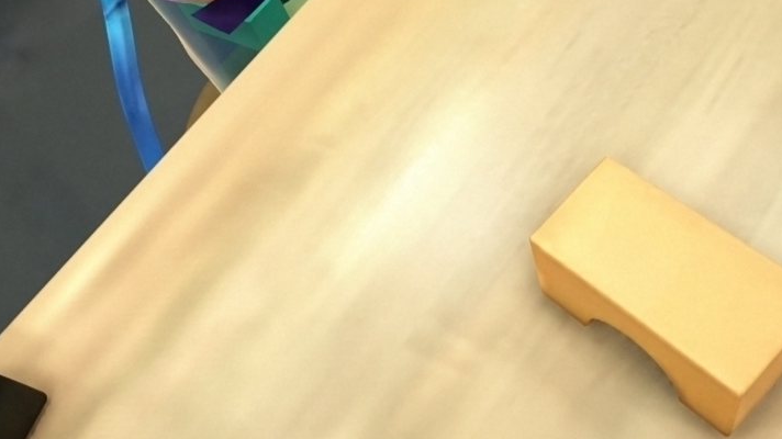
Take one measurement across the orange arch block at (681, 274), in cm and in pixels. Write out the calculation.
Real size ≈ 4.1 cm
Edge pixels: (630, 339), (719, 226)
Size in pixels = √((719 - 630)² + (339 - 226)²) = 144 px
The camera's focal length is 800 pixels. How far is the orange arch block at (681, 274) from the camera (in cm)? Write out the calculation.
Depth = focal length × real size / size in pixels = 800 × 4.1 / 144 = 22.8 cm
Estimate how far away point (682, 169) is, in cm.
28.7
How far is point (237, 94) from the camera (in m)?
0.36
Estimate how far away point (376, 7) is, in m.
0.37
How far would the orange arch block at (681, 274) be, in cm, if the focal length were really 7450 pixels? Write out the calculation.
Depth = focal length × real size / size in pixels = 7450 × 4.1 / 144 = 212.1 cm
